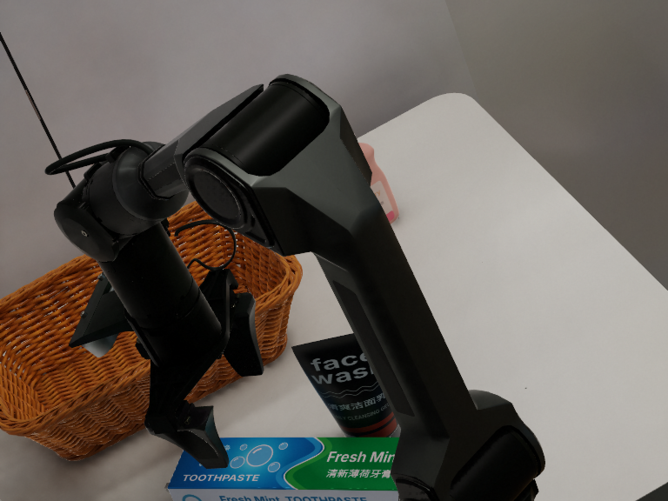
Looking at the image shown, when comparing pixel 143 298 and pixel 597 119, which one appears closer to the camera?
pixel 143 298

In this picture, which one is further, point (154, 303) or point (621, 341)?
point (621, 341)

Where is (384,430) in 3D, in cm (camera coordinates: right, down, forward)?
(4.1, 14.8, 176.7)

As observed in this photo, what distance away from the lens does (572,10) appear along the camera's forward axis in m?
2.18

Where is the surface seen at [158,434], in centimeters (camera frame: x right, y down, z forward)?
(-13.7, 14.3, 166.6)

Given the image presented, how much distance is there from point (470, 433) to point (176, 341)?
0.30m

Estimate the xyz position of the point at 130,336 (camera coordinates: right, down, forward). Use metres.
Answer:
(-0.190, 0.080, 2.002)

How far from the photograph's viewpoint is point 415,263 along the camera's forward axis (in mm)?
1970

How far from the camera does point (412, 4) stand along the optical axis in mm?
2101

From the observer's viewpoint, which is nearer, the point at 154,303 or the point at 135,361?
the point at 154,303

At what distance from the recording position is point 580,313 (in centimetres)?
185.1

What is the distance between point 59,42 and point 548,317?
0.52 metres

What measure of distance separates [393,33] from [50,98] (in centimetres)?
35.1

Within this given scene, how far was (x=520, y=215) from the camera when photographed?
6.478 ft

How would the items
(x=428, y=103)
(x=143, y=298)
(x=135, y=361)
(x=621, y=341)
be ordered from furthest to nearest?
(x=428, y=103), (x=135, y=361), (x=621, y=341), (x=143, y=298)

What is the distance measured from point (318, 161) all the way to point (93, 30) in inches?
26.22

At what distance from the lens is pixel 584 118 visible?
2.26 meters

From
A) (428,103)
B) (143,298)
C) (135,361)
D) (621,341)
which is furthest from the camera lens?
(428,103)

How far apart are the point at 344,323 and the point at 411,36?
34.0cm

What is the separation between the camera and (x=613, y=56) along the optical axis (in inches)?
87.96

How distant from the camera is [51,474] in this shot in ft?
6.26

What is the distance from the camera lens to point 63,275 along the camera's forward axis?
1974 millimetres

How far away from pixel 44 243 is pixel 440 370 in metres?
0.74
